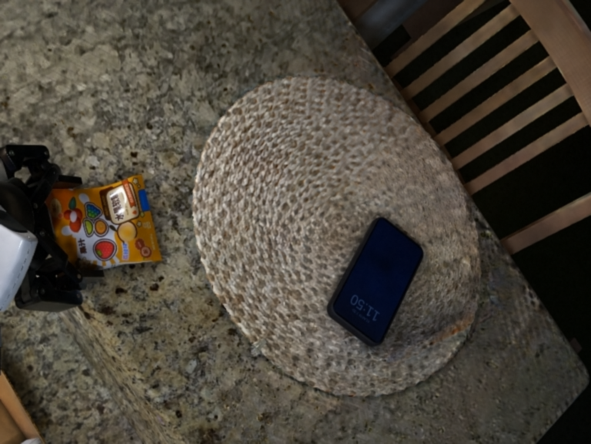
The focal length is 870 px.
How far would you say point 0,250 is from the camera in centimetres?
63.1

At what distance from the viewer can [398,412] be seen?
3.103 ft

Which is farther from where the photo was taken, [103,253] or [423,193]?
[423,193]

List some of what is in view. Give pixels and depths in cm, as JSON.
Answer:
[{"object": "chair", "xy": [543, 15], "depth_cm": 119.1}, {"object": "phone", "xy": [365, 299], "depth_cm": 95.4}, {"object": "woven placemat", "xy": [255, 227], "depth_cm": 93.5}]

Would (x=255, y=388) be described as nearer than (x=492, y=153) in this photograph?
Yes

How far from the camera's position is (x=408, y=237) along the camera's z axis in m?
1.011

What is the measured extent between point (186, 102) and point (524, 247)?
612 mm

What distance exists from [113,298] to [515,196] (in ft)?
6.170

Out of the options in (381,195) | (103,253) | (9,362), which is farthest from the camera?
(381,195)

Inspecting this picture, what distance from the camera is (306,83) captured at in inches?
40.71

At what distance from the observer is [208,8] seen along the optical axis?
1010 mm

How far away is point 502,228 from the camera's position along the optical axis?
2463 mm

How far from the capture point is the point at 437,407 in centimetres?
97.2

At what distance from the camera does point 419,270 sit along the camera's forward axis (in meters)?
1.019

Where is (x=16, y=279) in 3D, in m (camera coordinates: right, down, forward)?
(-0.205, 0.042, 0.638)

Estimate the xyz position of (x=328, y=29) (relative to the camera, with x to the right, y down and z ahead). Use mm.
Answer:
(41, -240, 1084)

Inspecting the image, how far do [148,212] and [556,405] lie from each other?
54.8 cm

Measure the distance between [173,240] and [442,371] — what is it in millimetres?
344
